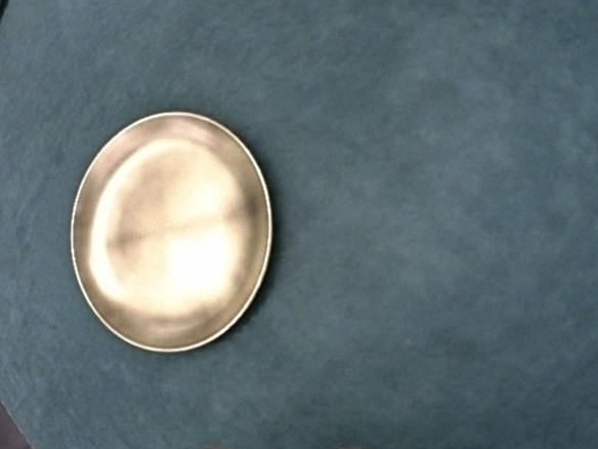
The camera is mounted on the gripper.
Of pixel 454,248 and the plate located at 154,239, nearest the camera position is pixel 454,248.
The range from the camera to pixel 312,358 is 19 centimetres.
From the lens, pixel 310,133 is about 20 centimetres away.
The range from the camera to pixel 32,375 is 23 centimetres.
Relative to the camera, pixel 294,6 sits at a depth of 20 centimetres.
Pixel 169,261 is at a depth of 21 centimetres.
The picture puts pixel 187,241 at a depth of 21 centimetres.
